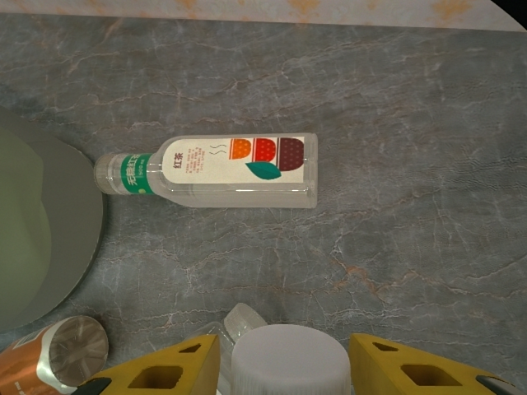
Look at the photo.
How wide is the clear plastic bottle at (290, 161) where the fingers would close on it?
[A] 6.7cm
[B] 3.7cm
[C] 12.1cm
A
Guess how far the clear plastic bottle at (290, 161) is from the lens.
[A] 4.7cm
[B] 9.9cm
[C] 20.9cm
C
